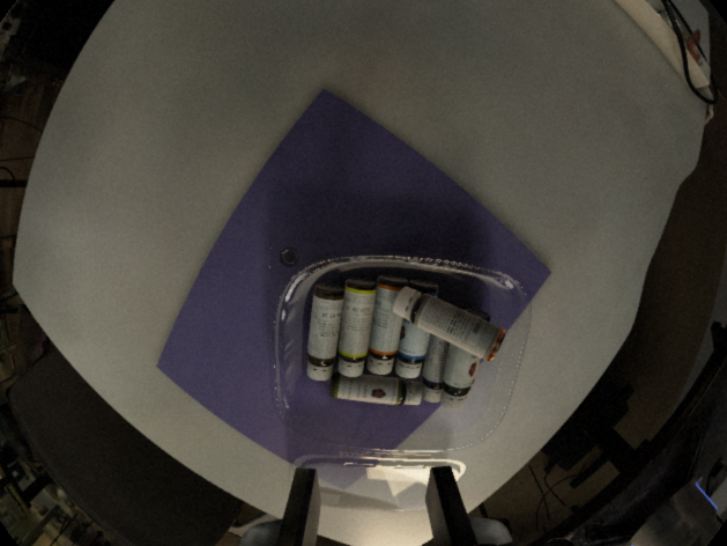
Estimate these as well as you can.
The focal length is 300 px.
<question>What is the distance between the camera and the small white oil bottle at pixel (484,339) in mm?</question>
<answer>By my estimate, the small white oil bottle at pixel (484,339) is 178 mm from the camera.</answer>
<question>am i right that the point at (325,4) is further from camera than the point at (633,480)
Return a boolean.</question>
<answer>False</answer>
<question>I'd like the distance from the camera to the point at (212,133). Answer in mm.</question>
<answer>Measured from the camera, the point at (212,133) is 230 mm away.</answer>
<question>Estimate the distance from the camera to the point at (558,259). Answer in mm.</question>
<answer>The scene depth at the point at (558,259) is 242 mm.</answer>
